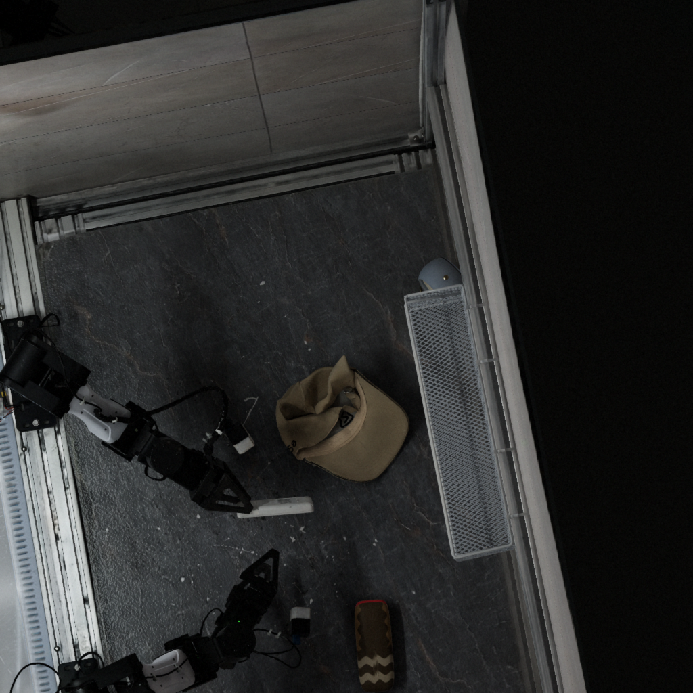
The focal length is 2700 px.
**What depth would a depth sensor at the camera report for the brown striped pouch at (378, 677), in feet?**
Roughly 15.3 ft.

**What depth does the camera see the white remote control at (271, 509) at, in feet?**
Roughly 15.0 ft.

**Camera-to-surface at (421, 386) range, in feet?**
Roughly 14.2 ft.

